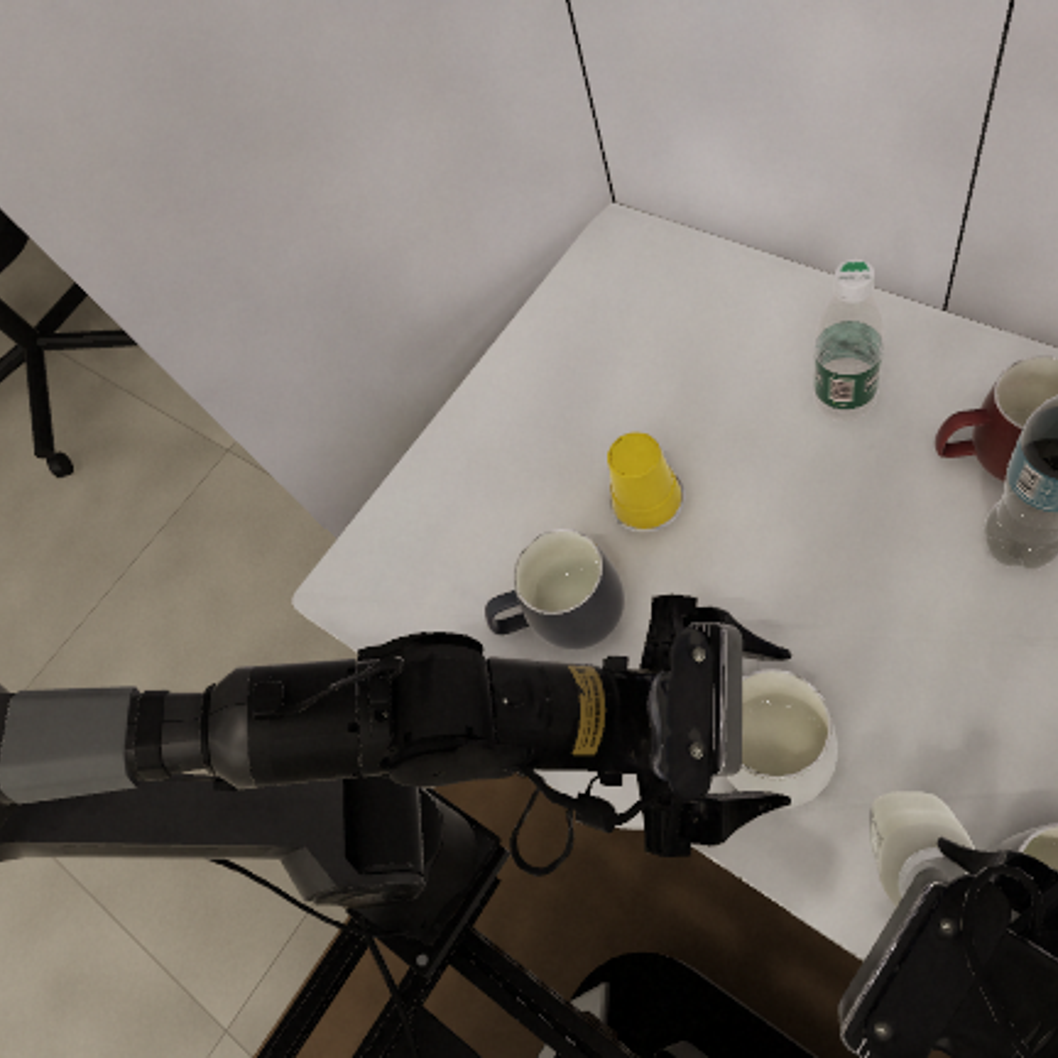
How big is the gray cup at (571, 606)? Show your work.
Real size ≈ 10.5 cm
Endpoints: (514, 567), (611, 633)
Apparent size = sqrt((611 - 514)^2 + (633 - 567)^2) = 117 px
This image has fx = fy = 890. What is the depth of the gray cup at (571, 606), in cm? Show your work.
Distance from the camera = focal length * real size / apparent size = 890 * 10.5 / 117 = 79.9 cm
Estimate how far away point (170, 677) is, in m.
1.731
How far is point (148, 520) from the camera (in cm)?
192.4
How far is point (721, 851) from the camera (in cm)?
71.0
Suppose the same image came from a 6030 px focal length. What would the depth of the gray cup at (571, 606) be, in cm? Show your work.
Distance from the camera = focal length * real size / apparent size = 6030 * 10.5 / 117 = 541.2 cm
